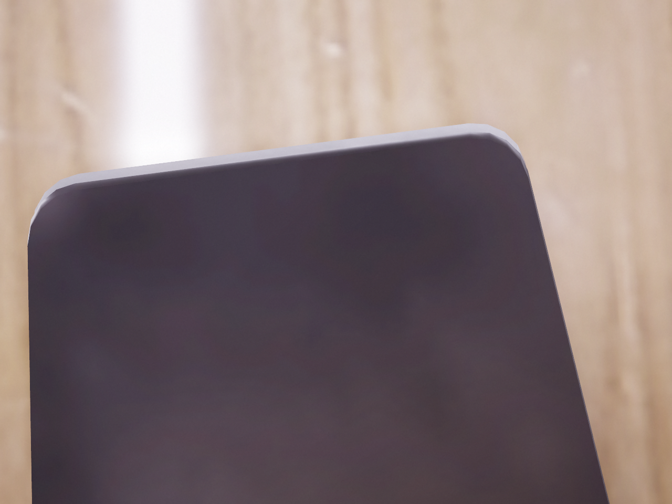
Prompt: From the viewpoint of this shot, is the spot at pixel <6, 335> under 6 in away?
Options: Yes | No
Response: Yes

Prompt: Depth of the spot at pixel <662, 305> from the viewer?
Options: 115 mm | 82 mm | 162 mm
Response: 115 mm

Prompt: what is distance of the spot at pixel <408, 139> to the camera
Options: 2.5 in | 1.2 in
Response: 2.5 in

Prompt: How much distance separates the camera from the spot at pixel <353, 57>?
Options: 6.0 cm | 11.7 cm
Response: 11.7 cm

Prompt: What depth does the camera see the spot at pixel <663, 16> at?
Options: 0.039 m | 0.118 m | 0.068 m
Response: 0.118 m

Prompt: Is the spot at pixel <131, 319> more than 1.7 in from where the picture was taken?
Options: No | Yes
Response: Yes

